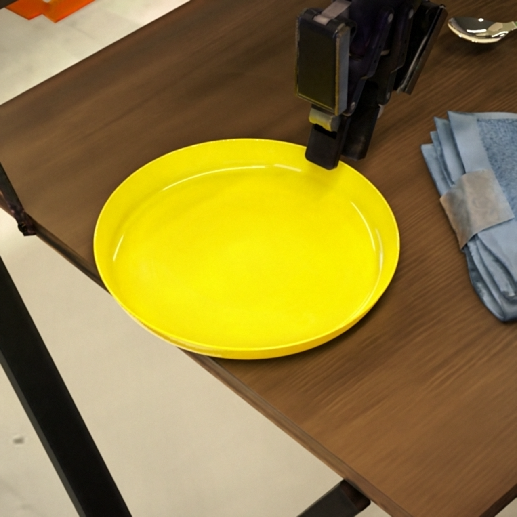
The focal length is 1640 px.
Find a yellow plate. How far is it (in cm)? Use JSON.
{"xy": [287, 236], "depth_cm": 100.9}
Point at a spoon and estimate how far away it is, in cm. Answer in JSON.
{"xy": [483, 32], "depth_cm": 115.8}
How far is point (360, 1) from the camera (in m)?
0.949
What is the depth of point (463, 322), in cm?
96.5
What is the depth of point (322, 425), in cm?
90.9
